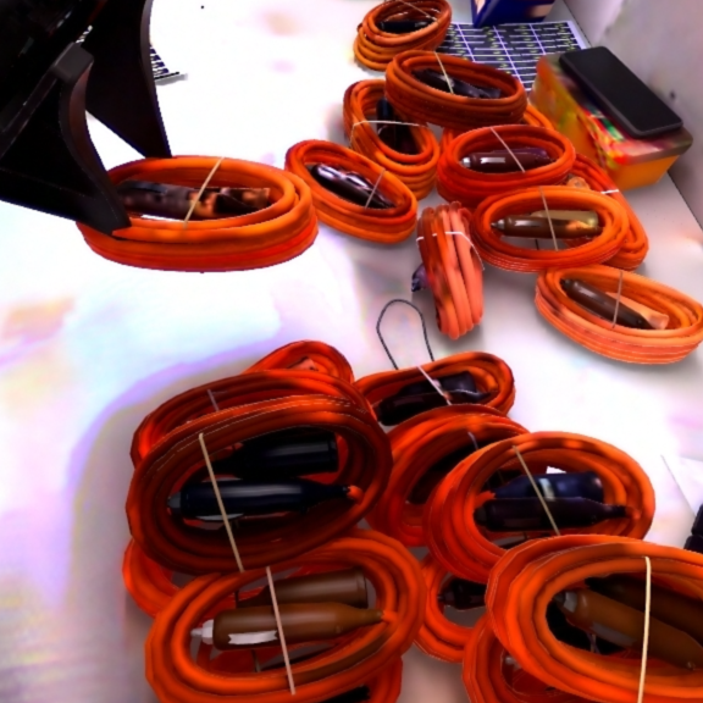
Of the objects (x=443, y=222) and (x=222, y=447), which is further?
(x=443, y=222)

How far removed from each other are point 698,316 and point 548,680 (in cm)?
35.3

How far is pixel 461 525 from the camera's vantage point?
36.2 centimetres

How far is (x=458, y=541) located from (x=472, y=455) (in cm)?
5.7

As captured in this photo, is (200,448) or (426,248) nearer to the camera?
(200,448)

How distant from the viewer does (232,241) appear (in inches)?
13.24

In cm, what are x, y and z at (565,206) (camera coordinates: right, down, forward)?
(20.6, -14.0, 56.5)

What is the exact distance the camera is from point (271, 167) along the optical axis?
37.3cm

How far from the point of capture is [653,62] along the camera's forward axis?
2.300ft

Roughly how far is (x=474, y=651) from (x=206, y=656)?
0.148m

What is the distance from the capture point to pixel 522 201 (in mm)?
554

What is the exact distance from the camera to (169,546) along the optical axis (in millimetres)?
328

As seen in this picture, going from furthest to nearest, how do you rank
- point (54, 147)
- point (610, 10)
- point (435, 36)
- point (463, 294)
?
point (610, 10)
point (435, 36)
point (463, 294)
point (54, 147)

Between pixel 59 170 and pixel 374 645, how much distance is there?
29.8 cm

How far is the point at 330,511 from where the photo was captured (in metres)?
0.359

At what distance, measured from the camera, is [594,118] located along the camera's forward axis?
622 millimetres

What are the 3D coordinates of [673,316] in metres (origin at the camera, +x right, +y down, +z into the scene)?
(0.294, -0.032, 0.541)

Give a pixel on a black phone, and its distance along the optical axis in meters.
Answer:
(619,100), 0.627 meters

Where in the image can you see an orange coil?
[280, 215]
